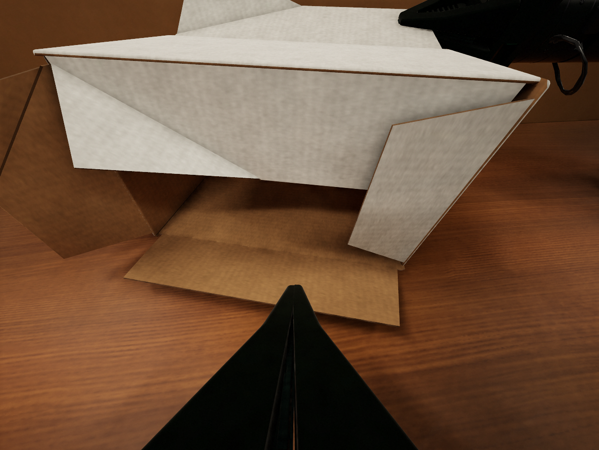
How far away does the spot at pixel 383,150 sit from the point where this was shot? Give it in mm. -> 102 millimetres
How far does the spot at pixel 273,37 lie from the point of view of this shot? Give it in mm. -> 180 millimetres
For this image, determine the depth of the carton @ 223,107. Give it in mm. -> 111 millimetres
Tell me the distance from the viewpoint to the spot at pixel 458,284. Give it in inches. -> 7.1 inches
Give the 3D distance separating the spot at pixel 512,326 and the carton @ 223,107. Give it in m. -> 0.249 metres
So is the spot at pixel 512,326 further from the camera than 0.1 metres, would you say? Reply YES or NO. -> YES
